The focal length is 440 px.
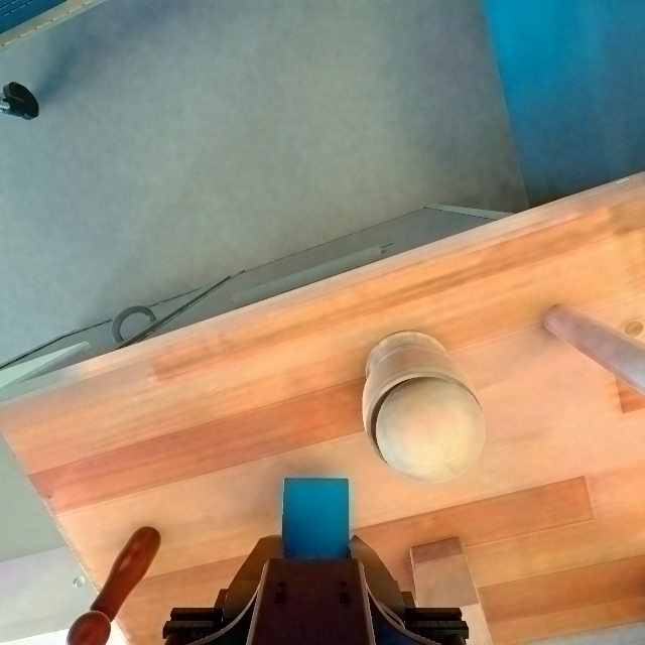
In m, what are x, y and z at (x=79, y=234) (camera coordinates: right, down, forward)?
(-0.432, -0.156, 0.773)

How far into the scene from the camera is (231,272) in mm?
771

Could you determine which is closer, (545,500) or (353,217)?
(545,500)

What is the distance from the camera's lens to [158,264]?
0.778 meters

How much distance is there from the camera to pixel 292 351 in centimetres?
22.6

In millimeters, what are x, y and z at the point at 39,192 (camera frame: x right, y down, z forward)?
(-491, -225, 758)

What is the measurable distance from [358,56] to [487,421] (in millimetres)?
627

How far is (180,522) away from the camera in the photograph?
10.36 inches

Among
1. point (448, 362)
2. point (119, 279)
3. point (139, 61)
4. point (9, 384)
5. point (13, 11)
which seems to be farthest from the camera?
point (119, 279)

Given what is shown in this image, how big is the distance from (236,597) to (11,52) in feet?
2.929

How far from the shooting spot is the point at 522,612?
0.859 ft

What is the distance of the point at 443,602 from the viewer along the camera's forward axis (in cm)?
21.5

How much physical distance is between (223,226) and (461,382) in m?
0.654

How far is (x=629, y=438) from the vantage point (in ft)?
0.738

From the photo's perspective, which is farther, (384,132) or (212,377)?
(384,132)

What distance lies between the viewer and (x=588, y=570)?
250mm

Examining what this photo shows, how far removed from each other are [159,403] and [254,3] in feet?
2.175
